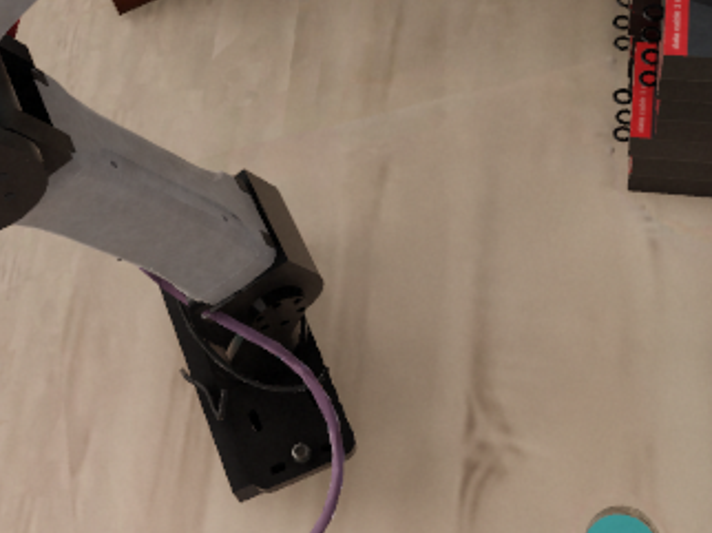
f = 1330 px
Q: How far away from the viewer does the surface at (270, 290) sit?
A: ~770 mm
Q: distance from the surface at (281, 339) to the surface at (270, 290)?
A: ~53 mm
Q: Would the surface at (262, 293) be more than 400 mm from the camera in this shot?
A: yes
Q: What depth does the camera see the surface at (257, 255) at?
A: ~737 mm
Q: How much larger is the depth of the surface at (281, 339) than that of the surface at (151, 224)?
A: ~139 mm
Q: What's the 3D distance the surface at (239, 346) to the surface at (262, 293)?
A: ~44 mm
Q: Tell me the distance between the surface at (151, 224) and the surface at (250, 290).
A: ~102 mm
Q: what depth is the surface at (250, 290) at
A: ~759 mm
